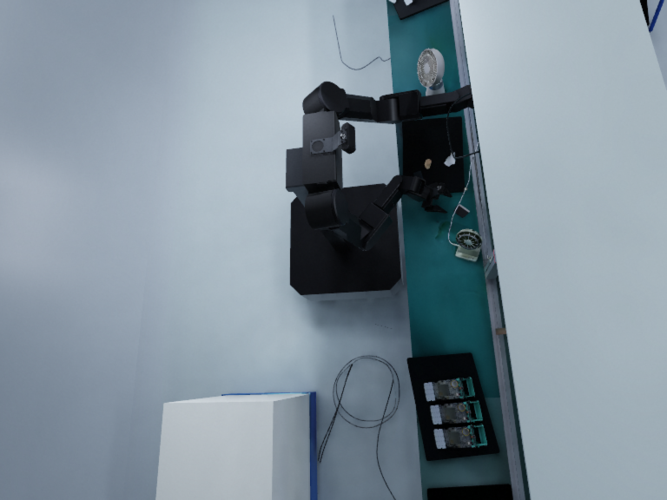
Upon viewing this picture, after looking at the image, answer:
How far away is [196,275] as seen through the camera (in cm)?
272.9

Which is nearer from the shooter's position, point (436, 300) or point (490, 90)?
point (490, 90)

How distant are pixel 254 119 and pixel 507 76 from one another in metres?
2.03

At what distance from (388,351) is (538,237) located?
1360 millimetres

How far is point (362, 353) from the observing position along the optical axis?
237.3 centimetres

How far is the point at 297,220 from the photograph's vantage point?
2413 mm

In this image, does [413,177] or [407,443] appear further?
[407,443]

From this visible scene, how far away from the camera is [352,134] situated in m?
1.34

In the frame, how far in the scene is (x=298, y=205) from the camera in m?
2.44

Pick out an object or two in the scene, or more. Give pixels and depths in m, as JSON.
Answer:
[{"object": "board", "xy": [445, 389], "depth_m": 1.542}, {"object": "desk fan", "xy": [436, 66], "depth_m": 1.728}]

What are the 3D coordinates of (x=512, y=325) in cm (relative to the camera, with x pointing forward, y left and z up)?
(110.4, -46.8, -19.8)

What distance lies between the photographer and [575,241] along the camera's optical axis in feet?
3.70

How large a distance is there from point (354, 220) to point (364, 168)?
1.25m

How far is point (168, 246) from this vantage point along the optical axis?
283.2cm

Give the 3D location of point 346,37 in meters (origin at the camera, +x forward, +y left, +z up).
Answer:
(2.998, -0.089, 1.505)

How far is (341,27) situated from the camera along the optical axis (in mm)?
3032

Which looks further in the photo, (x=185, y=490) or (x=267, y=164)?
(x=267, y=164)

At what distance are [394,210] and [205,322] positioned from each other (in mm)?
1349
